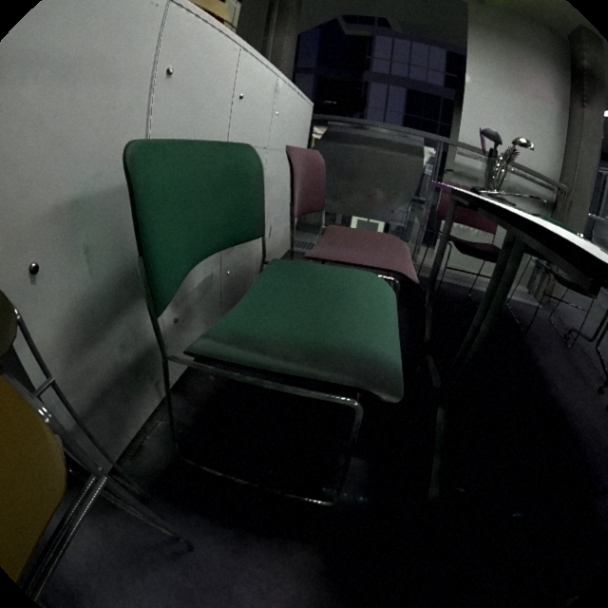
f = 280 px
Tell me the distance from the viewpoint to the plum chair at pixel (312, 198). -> 104.5 cm.
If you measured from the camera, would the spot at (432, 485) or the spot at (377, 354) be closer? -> The spot at (377, 354).
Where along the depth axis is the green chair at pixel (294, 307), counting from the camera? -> 59.2 cm.
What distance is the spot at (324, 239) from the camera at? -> 105.2 cm.
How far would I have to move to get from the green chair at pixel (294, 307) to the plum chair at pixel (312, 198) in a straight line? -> 62.5 cm.
